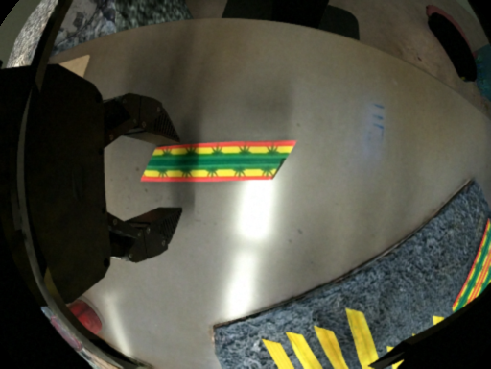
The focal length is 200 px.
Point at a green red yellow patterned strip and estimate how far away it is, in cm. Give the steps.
Location: (223, 164)
Opposite edges: (217, 142), (219, 180)
Span in the image = √((219 - 217)² + (180 - 142)²) = 38 px
Physical span ≈ 4.6 cm
Depth = focal length × physical span / span in the image = 200 × 4.6 / 38 = 24.2 cm
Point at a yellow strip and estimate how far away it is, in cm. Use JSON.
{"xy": [275, 347], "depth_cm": 22.0}
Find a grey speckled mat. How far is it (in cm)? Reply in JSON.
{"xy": [450, 251], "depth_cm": 18.9}
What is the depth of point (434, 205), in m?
0.224
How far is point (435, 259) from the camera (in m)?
0.196
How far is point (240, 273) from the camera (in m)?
0.250
